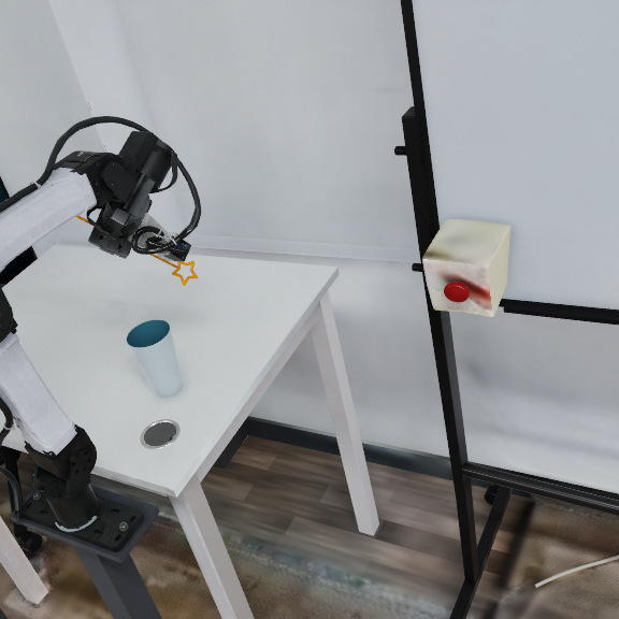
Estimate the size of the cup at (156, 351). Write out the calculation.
True size ~ 13.8 cm
Edge pixels: (142, 322), (178, 393)
Size in the image = sqrt((178 - 142)**2 + (393 - 322)**2) = 80 px
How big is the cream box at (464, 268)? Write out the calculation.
True size ~ 13.5 cm
Edge pixels: (461, 312), (468, 220)
Size in the image = sqrt((468 - 461)**2 + (312 - 220)**2) = 92 px
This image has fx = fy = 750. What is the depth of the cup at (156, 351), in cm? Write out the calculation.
Depth = focal length * true size / size in the image = 750 * 13.8 / 80 = 129.4 cm
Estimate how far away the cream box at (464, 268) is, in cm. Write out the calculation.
Depth = focal length * true size / size in the image = 750 * 13.5 / 92 = 110.1 cm
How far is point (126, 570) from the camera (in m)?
1.186
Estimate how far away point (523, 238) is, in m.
1.080
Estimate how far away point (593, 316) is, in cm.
107.3
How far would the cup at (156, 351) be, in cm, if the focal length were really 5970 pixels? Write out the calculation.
Depth = focal length * true size / size in the image = 5970 * 13.8 / 80 = 1029.8 cm
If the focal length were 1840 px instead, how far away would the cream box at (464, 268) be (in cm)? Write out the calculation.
Depth = focal length * true size / size in the image = 1840 * 13.5 / 92 = 270.0 cm
